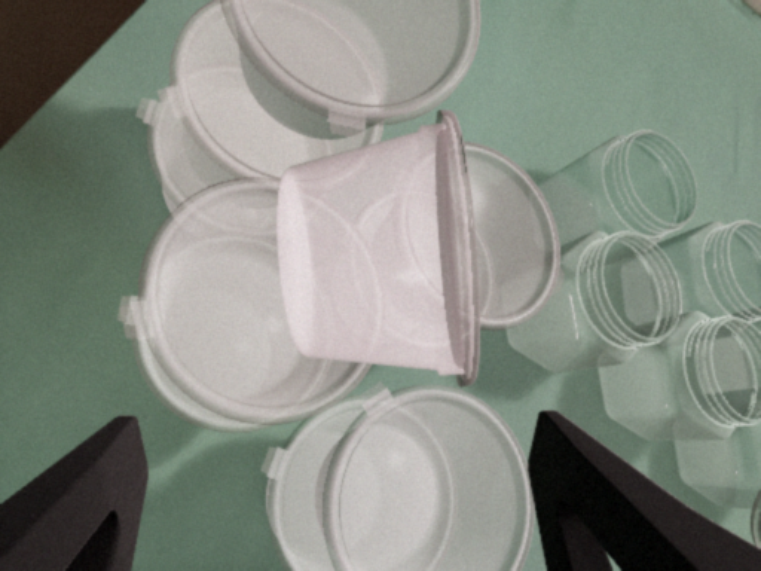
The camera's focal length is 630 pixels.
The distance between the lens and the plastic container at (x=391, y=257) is 13.9 cm.
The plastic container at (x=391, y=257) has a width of 4.6 cm.
